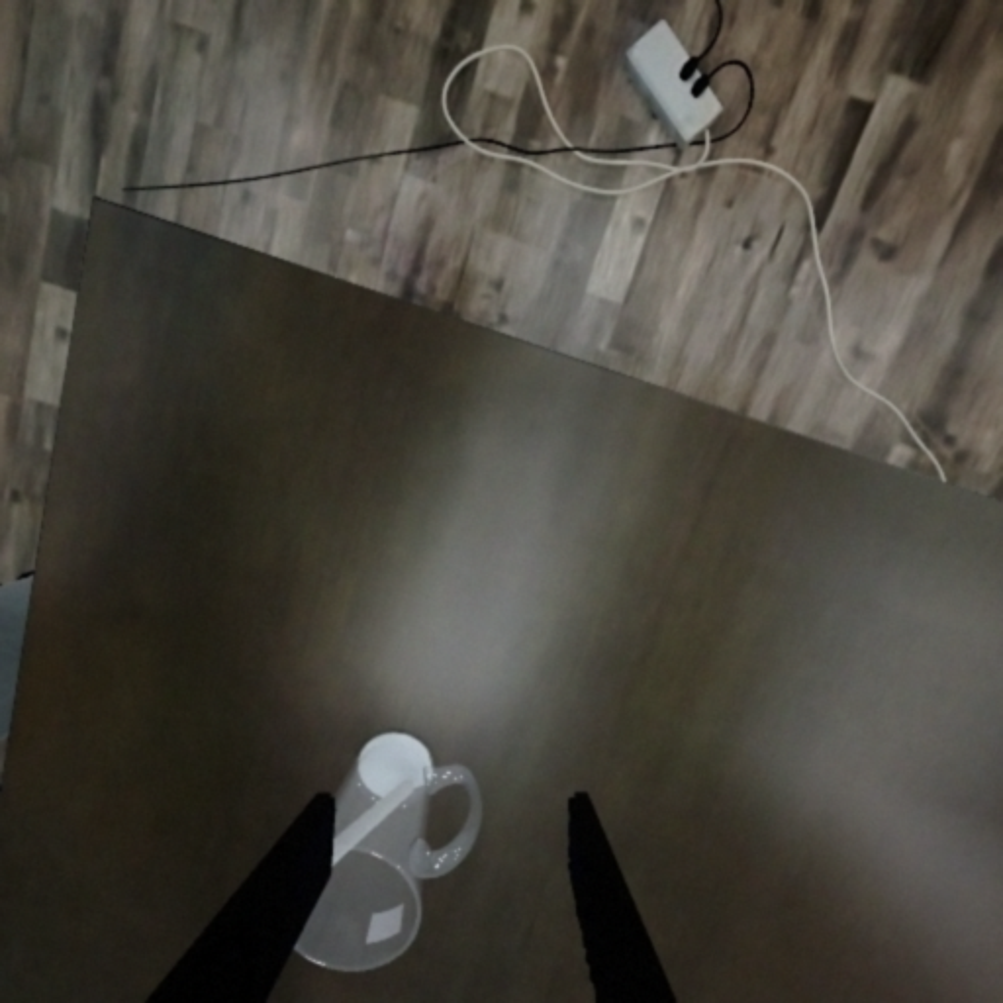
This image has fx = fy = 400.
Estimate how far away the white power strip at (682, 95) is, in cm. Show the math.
True size ≈ 24.3 cm
Opposite edges: (642, 37), (705, 129)
Size in the image = √((705 - 642)² + (129 - 37)²) = 112 px
Distance = focal length · true size / size in the image = 400 · 24.3 / 112 = 86.8 cm
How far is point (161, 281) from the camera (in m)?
0.27
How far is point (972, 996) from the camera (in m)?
0.35
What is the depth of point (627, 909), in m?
0.08
